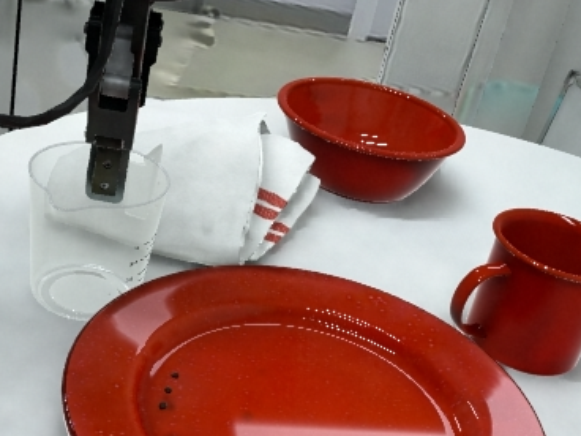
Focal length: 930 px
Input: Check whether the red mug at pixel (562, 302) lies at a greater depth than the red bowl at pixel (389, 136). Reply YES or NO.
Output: NO
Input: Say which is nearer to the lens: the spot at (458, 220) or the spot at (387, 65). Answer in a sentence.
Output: The spot at (458, 220) is nearer.
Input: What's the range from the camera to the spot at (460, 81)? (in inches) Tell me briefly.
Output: 77.1 inches.
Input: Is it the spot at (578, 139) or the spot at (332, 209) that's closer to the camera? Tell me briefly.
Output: The spot at (332, 209), it seems.
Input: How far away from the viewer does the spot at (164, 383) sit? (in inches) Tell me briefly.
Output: Estimated at 19.8 inches.
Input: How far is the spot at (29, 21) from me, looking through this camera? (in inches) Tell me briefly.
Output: Roughly 68.5 inches.
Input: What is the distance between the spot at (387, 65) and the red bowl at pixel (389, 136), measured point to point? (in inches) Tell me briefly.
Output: Approximately 42.0 inches.
